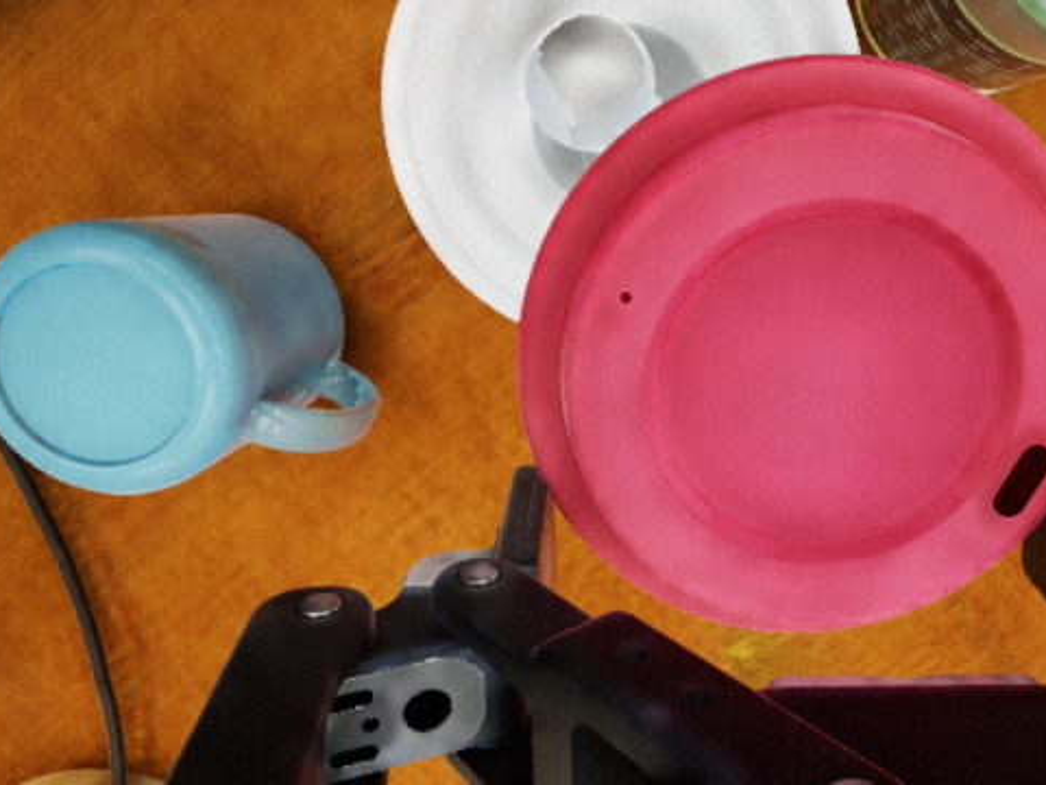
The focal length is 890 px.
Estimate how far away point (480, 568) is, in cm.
11.3
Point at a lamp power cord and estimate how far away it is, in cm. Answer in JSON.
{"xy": [101, 657], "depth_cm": 35.0}
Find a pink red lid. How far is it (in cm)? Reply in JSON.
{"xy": [831, 339], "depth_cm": 13.5}
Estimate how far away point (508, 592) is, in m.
0.108
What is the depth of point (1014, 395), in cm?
13.4
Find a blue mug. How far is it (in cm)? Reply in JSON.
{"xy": [107, 345], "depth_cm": 24.5}
